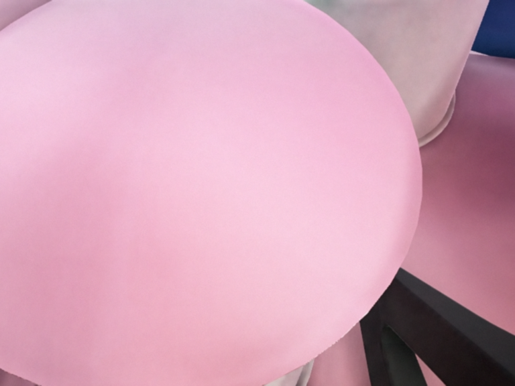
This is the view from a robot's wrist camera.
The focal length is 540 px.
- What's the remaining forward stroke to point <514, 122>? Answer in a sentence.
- Measured along the approach axis, the fingertips are short of point <514, 122> by 75 millimetres.
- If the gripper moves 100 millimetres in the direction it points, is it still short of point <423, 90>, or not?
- No
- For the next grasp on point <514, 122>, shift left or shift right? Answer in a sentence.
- Horizontally, point <514, 122> is offset from the gripper to the right.
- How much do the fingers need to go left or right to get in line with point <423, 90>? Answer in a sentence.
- To line the gripper up with point <423, 90>, it needs to move 68 millimetres to the right.
